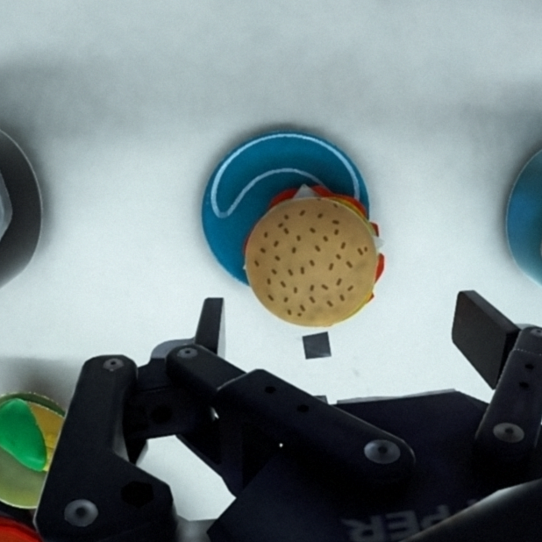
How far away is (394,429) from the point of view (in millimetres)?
87

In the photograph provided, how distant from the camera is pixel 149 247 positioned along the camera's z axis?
0.28 meters

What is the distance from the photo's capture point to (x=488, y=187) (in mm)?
275

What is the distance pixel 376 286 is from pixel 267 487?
0.23 meters

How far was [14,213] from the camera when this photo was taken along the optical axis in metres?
0.21

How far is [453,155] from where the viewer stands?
26.6 cm

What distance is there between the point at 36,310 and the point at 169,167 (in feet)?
0.46

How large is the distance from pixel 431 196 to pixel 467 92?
72mm

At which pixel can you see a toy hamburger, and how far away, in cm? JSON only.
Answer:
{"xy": [318, 230], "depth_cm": 20.9}

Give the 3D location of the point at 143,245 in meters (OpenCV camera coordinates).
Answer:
(-0.079, -0.016, 0.274)

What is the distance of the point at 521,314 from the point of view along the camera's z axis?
0.31 meters

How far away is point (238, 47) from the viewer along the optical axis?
23.8cm

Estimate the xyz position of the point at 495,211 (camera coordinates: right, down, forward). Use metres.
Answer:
(0.152, -0.038, 0.281)

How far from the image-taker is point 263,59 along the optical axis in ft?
0.79

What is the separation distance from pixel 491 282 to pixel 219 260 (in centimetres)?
19.1

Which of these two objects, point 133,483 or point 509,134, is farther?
point 509,134

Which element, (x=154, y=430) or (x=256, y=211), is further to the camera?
(x=256, y=211)
